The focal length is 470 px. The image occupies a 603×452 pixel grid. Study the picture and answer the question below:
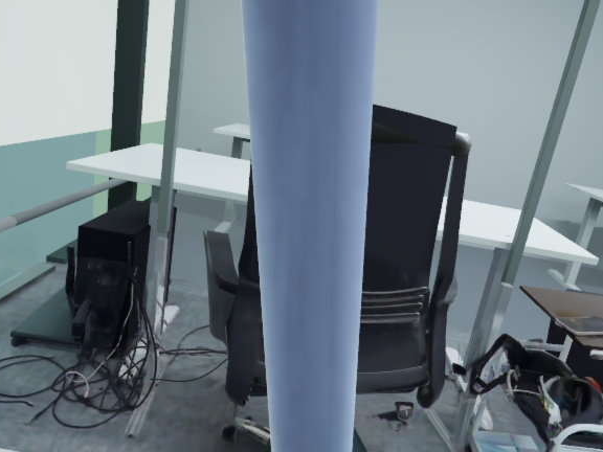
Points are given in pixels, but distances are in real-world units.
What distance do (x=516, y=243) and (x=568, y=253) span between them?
0.206m

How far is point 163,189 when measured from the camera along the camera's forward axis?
143.2 cm

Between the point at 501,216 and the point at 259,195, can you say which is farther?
the point at 501,216

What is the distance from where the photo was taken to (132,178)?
4.949 ft

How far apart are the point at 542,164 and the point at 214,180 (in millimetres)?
1039

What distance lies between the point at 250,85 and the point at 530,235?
1756 mm

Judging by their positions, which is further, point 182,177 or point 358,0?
point 182,177

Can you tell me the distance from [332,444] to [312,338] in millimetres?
11

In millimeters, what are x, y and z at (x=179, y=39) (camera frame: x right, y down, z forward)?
(-338, -519, 1312)

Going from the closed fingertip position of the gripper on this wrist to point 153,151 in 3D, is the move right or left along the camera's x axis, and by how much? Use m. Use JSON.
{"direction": "left", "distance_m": 0.611}

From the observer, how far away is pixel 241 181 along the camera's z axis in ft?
5.462

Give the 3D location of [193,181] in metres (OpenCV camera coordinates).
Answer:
(-0.353, -0.145, 1.542)

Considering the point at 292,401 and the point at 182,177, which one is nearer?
the point at 292,401

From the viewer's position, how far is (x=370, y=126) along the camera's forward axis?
0.025m

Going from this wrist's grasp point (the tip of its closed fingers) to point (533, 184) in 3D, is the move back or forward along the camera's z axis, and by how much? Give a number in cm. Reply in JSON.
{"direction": "forward", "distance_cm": 124.2}

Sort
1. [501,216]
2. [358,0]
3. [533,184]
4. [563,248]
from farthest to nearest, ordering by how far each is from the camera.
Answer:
[501,216] → [563,248] → [533,184] → [358,0]

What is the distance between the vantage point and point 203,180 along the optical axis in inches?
62.28

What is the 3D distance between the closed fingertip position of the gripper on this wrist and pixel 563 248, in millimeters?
1637

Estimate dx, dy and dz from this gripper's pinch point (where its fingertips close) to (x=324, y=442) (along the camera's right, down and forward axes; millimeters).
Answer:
(0, -29, -60)

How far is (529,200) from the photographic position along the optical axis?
53.11 inches

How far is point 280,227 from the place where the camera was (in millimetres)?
26

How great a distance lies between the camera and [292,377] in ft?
0.105

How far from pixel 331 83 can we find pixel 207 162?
6.362 ft

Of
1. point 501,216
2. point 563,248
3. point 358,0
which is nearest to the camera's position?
point 358,0

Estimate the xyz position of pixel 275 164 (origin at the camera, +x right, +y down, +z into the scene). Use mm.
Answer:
(-1, -3, 25)

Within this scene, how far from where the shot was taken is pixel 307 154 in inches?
0.95
